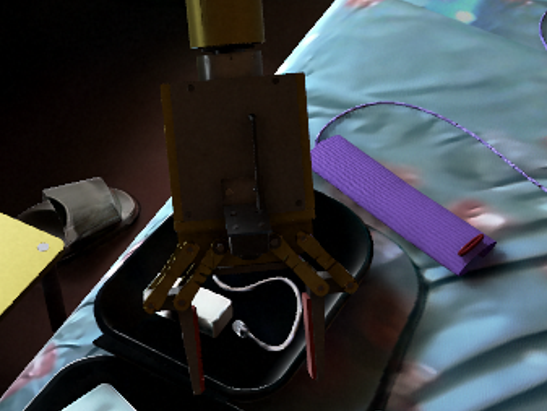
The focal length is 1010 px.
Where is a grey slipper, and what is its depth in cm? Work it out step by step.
Pixel: (67, 215)
Edges: (61, 185), (89, 241)
Span in pixels = √((89 − 61)² + (241 − 185)²) = 63 px
Real span ≈ 9.3 cm
Depth = focal length × real span ÷ span in pixels = 1010 × 9.3 ÷ 63 = 149.1 cm
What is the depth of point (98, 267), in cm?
144.2
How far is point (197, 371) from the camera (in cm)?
67.3
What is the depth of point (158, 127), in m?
1.65
